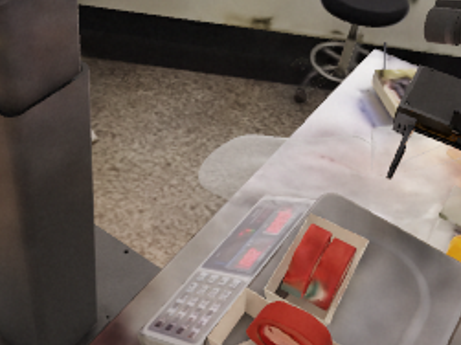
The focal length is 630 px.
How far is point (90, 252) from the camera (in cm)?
110.8
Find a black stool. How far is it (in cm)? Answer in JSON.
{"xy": [348, 4], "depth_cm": 225.3}
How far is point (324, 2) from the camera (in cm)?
230.2
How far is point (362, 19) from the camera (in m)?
2.218
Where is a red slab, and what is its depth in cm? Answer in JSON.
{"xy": [333, 278], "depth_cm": 72.6}
